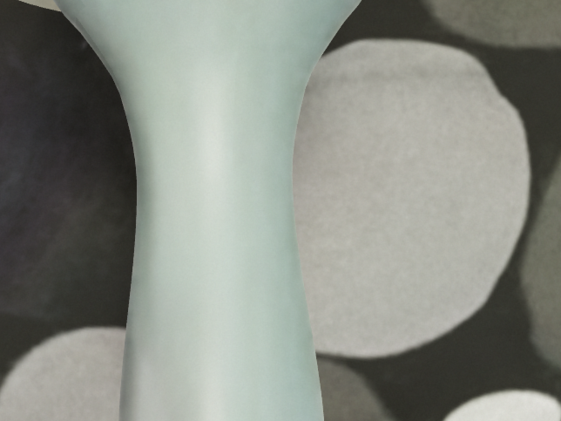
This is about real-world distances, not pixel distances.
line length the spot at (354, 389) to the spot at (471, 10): 106 millimetres
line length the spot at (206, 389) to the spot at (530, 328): 201 millimetres
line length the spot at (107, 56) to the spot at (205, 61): 13 millimetres
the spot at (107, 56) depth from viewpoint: 131 millimetres
